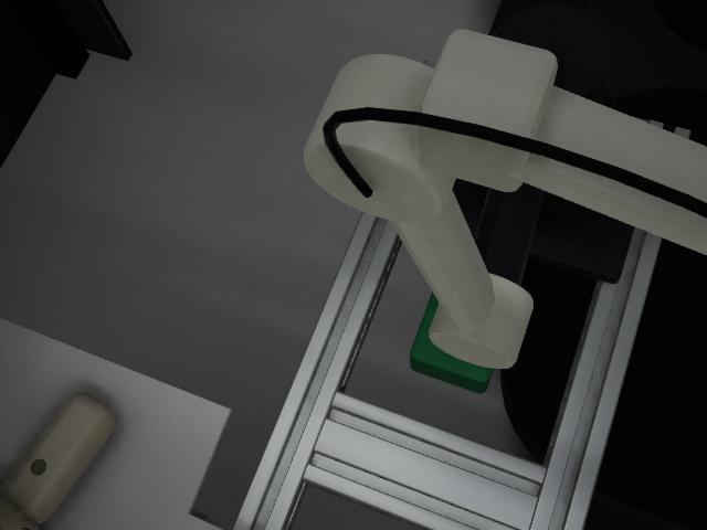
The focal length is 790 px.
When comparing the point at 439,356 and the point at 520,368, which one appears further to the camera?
the point at 520,368

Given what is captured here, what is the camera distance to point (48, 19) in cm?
139.2

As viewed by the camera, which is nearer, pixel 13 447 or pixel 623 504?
pixel 13 447

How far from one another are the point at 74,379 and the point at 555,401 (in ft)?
1.476

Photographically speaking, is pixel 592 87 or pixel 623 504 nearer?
pixel 592 87

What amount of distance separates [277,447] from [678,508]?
0.413 m

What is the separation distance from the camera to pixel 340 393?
502 millimetres

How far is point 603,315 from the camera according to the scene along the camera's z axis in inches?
19.93

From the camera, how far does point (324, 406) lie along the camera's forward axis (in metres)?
0.500

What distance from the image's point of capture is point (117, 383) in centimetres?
49.4

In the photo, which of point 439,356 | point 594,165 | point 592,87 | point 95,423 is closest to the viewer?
point 594,165

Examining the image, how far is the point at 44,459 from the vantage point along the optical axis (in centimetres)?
45.0

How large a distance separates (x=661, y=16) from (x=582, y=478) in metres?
0.488

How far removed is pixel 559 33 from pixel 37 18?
1.192 metres

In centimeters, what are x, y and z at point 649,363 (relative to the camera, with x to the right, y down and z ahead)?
(28.3, 9.5, 75.4)

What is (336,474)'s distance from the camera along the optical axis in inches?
19.09

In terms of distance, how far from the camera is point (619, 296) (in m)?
0.519

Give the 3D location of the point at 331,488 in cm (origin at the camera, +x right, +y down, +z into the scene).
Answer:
(-1.3, 13.7, 48.1)

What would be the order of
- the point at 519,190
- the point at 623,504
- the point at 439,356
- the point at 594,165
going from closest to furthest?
the point at 594,165 → the point at 519,190 → the point at 439,356 → the point at 623,504

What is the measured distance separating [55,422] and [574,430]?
0.310m

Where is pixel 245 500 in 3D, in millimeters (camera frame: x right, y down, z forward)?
(-66, 145, 483)

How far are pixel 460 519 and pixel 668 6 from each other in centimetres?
53.1

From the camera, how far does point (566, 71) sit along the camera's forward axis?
1.344ft
